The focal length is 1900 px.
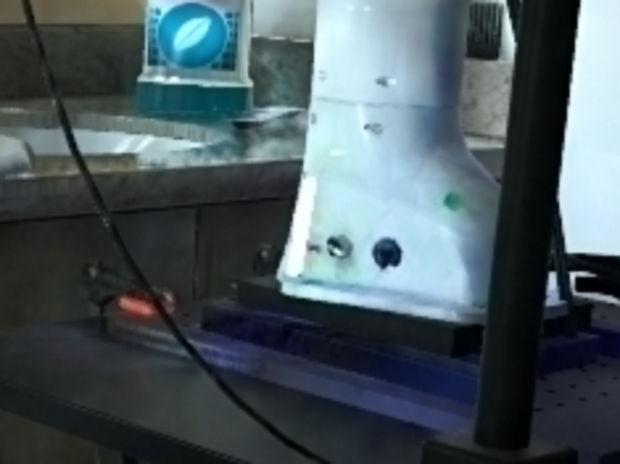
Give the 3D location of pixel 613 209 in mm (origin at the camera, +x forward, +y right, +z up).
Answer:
(1926, 300, 22)

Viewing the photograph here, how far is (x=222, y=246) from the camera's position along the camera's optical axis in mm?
1701

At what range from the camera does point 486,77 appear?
199.9 cm

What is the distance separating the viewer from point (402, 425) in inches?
49.12

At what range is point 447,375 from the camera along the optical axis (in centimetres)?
127.0

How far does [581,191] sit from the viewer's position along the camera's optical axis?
1.95 m

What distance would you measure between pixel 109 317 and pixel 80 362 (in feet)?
0.32

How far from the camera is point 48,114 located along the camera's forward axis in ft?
6.61

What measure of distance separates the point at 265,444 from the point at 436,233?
0.786 feet

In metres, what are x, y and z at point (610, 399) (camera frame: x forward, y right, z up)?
(1.303, 0.202, -0.113)

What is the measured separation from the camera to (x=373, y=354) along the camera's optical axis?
1312 millimetres

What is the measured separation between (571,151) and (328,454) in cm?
85.6

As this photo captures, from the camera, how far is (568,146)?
1957 mm
